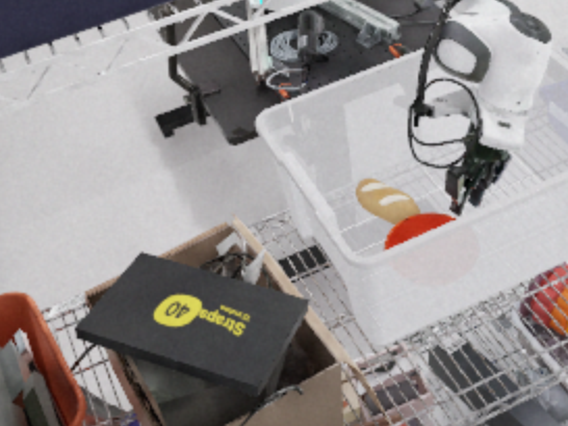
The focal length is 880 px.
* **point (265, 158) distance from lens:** 2.83 metres
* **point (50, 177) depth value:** 2.90 metres
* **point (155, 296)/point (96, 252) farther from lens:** point (96, 252)
